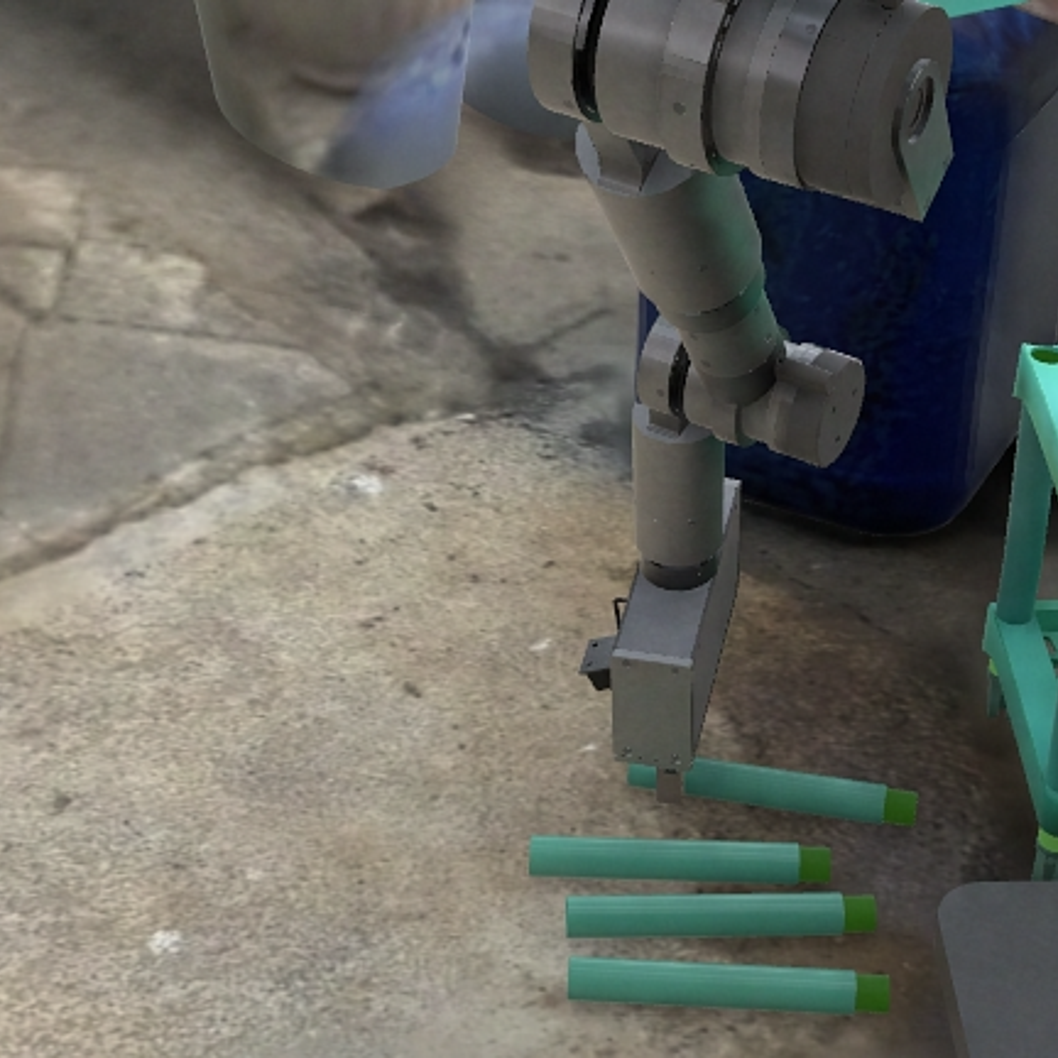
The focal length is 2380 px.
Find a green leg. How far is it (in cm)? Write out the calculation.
Position in the image: (789, 860)
Edges: (529, 855), (829, 865)
Span in the image = sqrt((829 - 529)**2 + (865 - 855)**2) = 300 px
Physical span ~ 16.9 cm
Depth = focal length * physical span / span in the image = 2380 * 16.9 / 300 = 134.1 cm
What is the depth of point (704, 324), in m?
1.075
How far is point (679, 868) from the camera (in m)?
1.338
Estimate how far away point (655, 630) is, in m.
1.262
